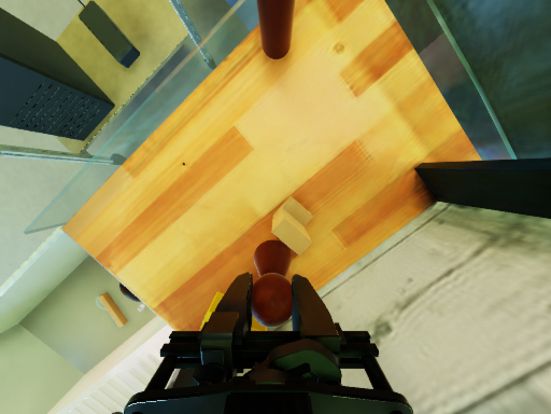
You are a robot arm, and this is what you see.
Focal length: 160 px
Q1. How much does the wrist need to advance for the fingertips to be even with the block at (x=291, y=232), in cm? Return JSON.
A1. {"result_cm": 1.1}

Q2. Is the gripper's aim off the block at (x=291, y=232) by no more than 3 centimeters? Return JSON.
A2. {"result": false}

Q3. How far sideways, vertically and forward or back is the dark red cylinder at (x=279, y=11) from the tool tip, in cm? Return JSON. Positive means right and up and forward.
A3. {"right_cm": 0.5, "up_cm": 18.8, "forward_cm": 2.4}

